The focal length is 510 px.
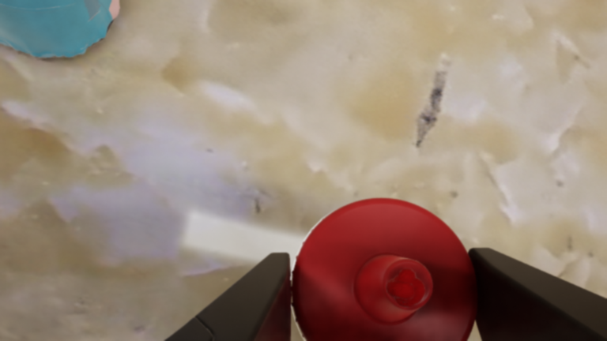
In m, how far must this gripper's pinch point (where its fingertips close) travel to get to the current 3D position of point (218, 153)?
0.09

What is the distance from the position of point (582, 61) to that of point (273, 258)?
184 millimetres

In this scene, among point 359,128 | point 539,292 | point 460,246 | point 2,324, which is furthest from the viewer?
point 359,128

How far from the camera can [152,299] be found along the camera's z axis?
0.568 ft

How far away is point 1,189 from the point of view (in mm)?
165

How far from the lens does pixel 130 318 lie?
17.1 cm

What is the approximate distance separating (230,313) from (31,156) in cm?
12.4

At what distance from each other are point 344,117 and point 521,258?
9.3cm

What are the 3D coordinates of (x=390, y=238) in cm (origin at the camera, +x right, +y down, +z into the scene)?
(1.8, 1.4, 10.2)

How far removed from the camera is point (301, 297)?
10.1cm

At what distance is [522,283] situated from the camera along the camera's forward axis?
85mm

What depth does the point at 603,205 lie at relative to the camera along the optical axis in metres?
0.22

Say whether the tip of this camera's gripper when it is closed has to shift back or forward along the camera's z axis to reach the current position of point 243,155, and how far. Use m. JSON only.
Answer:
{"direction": "forward", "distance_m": 0.073}

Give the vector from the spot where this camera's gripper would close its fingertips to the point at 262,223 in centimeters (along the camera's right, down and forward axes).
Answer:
(-2.9, -0.3, 7.3)

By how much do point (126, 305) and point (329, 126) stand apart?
0.314 feet

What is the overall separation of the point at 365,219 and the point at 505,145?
0.416 ft

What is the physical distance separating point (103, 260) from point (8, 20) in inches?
3.13

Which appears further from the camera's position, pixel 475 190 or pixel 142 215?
pixel 475 190

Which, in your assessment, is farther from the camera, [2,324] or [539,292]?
[2,324]

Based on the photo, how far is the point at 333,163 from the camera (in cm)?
19.1

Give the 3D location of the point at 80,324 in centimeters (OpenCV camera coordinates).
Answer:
(-7.4, 5.1, 16.7)

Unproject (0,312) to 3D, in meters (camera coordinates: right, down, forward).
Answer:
(-0.097, 0.046, 0.163)

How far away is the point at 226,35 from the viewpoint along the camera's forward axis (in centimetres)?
18.6

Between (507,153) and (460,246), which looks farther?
(507,153)

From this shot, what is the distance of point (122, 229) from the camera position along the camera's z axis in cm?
17.3

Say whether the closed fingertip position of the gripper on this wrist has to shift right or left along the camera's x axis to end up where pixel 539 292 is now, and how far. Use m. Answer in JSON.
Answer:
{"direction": "right", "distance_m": 0.024}

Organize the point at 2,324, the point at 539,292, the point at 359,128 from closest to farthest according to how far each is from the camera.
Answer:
1. the point at 539,292
2. the point at 2,324
3. the point at 359,128
